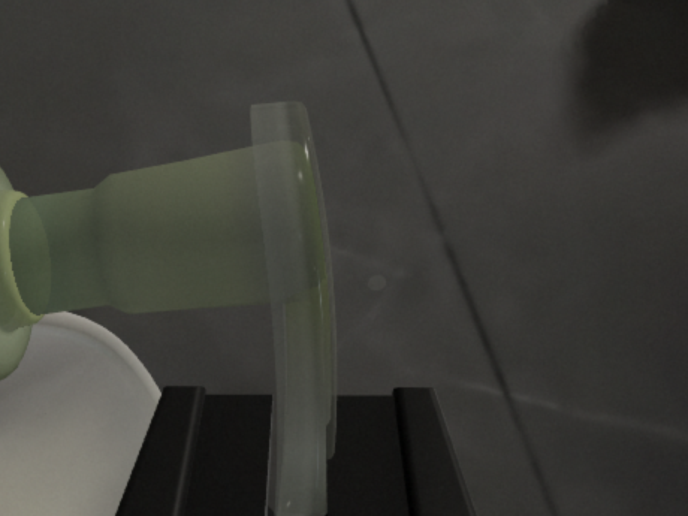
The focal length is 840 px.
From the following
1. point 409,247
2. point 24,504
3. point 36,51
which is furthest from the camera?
point 36,51

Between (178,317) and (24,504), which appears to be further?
(178,317)

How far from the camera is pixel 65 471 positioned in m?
0.404

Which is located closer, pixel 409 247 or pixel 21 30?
pixel 409 247

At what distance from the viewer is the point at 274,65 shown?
1.717 feet

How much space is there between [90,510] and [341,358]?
0.162 metres

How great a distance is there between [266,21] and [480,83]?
0.459ft

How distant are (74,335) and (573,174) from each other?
29.1 cm

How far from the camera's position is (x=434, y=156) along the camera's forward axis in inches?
19.78

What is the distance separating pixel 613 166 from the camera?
1.597ft

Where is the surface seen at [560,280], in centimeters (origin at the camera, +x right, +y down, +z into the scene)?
(12.2, 1.2, 48.4)

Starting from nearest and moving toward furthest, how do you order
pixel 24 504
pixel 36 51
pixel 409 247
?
pixel 24 504 < pixel 409 247 < pixel 36 51

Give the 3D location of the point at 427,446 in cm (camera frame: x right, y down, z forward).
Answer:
(0.8, 1.9, 8.6)

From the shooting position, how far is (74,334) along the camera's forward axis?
36.3 cm

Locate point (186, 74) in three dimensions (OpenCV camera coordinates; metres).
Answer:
(-0.101, -0.118, 0.531)

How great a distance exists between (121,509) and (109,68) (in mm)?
502

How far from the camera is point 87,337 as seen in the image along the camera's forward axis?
0.373 metres

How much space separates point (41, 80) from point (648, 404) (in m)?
0.422

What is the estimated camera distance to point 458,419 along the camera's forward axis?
484 mm

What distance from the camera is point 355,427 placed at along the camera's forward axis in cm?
9.0

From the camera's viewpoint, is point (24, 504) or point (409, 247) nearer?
point (24, 504)

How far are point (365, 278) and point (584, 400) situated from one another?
0.456 ft

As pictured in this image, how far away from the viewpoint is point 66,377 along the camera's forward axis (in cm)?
38.3
